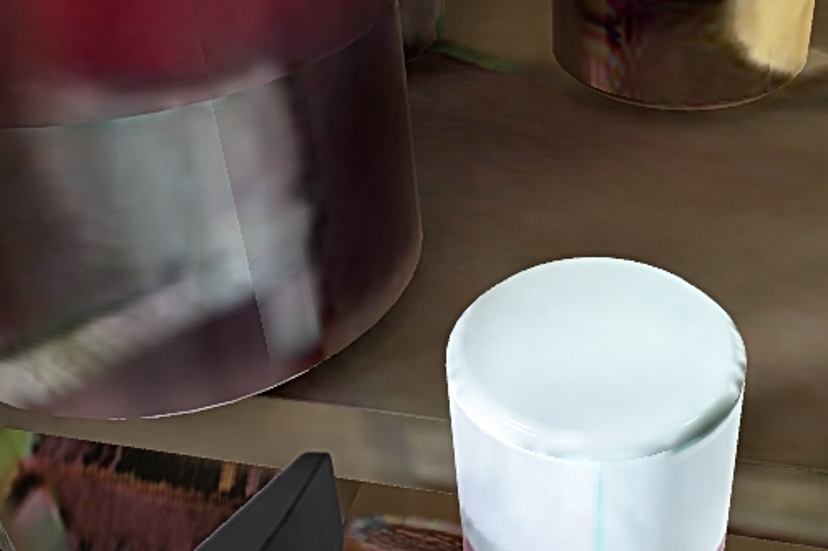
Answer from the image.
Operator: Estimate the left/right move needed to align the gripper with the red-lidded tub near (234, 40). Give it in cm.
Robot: Close to 3.9 centimetres left.
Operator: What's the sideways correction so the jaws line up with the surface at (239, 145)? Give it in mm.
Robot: Probably 41 millimetres left.
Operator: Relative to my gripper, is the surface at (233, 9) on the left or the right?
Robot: Confirmed: left.
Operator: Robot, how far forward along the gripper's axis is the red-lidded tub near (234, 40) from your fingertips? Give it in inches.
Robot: Looks like 0.9 inches.
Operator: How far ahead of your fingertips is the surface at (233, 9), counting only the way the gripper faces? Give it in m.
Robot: Approx. 0.023 metres.
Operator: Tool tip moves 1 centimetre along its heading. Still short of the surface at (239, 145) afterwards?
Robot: yep
